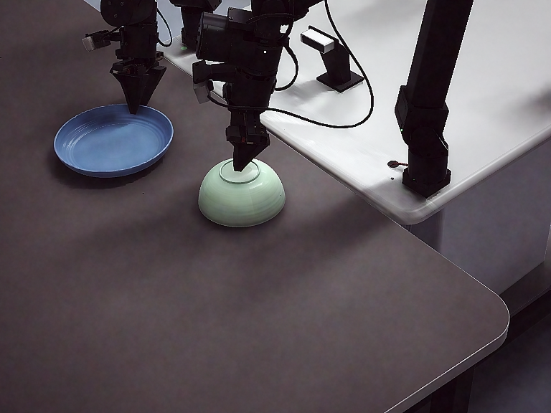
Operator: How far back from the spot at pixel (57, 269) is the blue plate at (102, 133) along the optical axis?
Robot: 0.25 m
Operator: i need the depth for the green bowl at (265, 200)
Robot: 1.31 m
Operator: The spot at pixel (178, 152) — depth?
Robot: 1.47 m
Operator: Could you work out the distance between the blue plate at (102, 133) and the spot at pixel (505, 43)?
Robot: 0.78 m
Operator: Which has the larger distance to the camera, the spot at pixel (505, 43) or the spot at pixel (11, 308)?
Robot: The spot at pixel (505, 43)
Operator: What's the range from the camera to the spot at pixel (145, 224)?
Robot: 1.33 m
